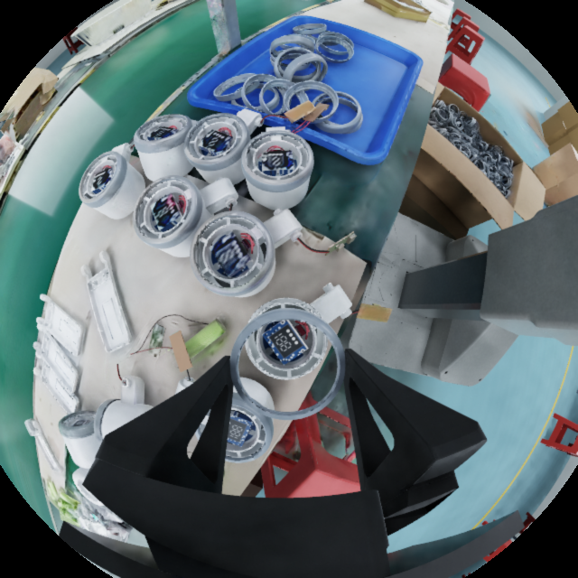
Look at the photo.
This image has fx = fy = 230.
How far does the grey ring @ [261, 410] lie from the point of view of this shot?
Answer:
I'd estimate 10.6 cm.
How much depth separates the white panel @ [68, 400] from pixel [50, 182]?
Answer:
3.3 cm behind.
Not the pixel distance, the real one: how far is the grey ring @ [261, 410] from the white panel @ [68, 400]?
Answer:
I get 29.7 cm.
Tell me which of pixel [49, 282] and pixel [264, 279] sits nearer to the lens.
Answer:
Pixel [264, 279] is closer to the camera.
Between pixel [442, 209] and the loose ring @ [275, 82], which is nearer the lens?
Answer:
The nearer one is the loose ring @ [275, 82].
